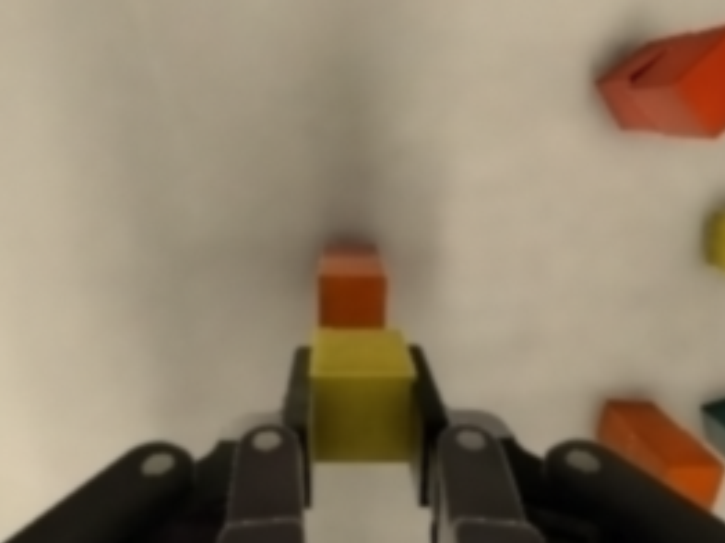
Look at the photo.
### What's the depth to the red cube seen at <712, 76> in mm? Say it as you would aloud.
one hundred fifty-two millimetres

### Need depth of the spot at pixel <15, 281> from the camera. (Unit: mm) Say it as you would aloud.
two hundred fourteen millimetres

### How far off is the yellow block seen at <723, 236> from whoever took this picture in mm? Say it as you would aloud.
two hundred sixteen millimetres

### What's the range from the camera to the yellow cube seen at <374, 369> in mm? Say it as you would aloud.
one hundred nine millimetres

